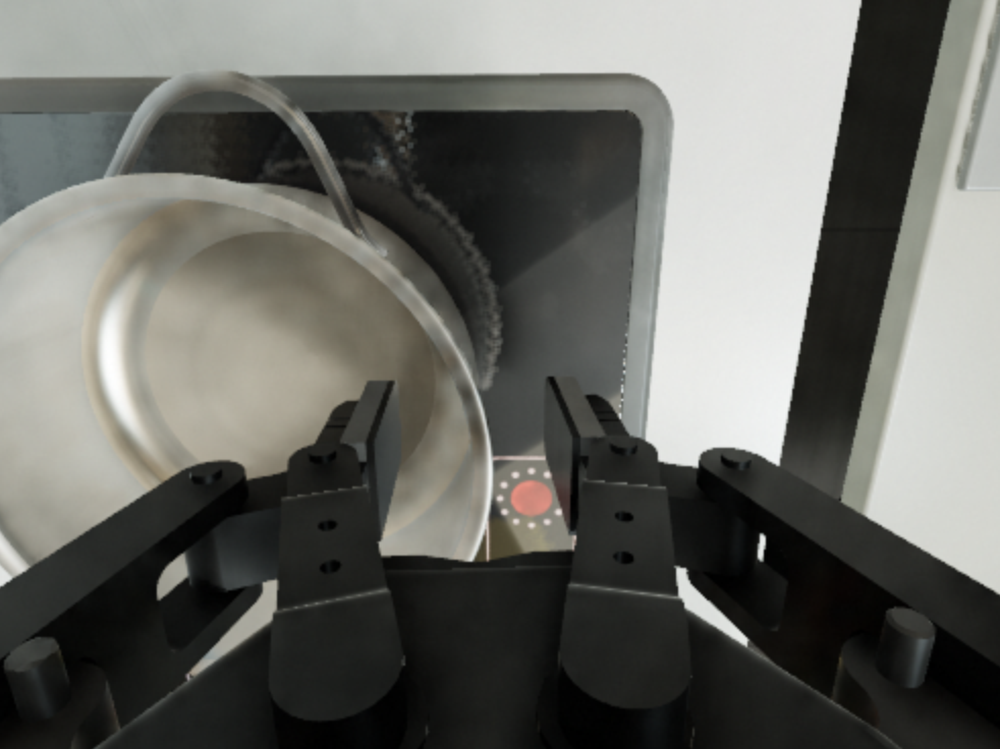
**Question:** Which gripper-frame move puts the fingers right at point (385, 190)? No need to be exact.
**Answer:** left by 1 inch, up by 2 inches, forward by 1 inch

